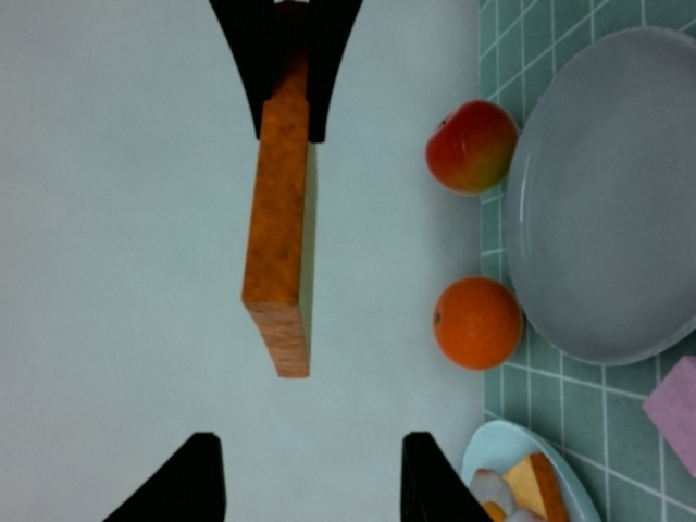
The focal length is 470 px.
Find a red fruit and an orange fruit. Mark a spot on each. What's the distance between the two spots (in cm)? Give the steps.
Red fruit: pixel (473, 127), depth ≈ 34.5 cm
Orange fruit: pixel (470, 310), depth ≈ 34.2 cm
Gap across the image ≈ 13.4 cm
Depth gap = 34.5 - 34.2 = 0.3 cm
Distance = sqrt(gap across the image^2 + depth gap^2) = sqrt(13.4^2 + 0.3^2) = 13.4 cm
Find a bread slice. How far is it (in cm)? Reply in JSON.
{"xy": [286, 245], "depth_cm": 12.8}
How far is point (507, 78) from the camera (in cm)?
40.4
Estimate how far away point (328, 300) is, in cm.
41.3
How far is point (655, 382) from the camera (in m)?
0.25
